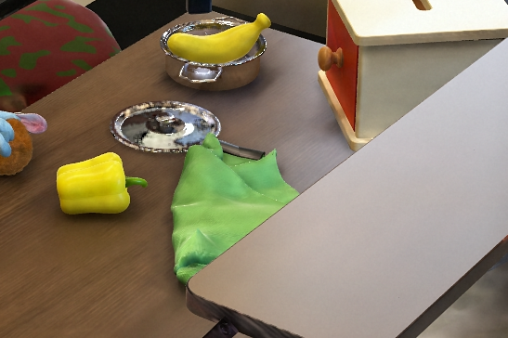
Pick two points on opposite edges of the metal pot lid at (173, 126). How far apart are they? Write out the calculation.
Real span ≈ 9.9 cm
Edge pixels: (109, 126), (221, 126)
Span in the image = 221 - 109 = 112 px
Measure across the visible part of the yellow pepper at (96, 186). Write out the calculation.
Real span ≈ 6.3 cm
Edge pixels: (59, 198), (131, 177)
Span in the image = sqrt((131 - 59)^2 + (198 - 177)^2) = 75 px
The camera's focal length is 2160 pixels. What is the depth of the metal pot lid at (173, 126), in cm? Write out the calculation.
Distance = focal length * real span / span in the image = 2160 * 9.9 / 112 = 190.9 cm
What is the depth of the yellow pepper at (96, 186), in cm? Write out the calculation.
Distance = focal length * real span / span in the image = 2160 * 6.3 / 75 = 181.4 cm
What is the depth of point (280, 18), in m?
3.787
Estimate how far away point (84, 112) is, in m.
1.948
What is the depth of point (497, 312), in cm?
296.2
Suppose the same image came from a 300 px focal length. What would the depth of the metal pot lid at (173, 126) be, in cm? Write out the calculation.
Distance = focal length * real span / span in the image = 300 * 9.9 / 112 = 26.5 cm
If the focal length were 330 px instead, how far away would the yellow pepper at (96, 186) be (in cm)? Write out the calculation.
Distance = focal length * real span / span in the image = 330 * 6.3 / 75 = 27.7 cm
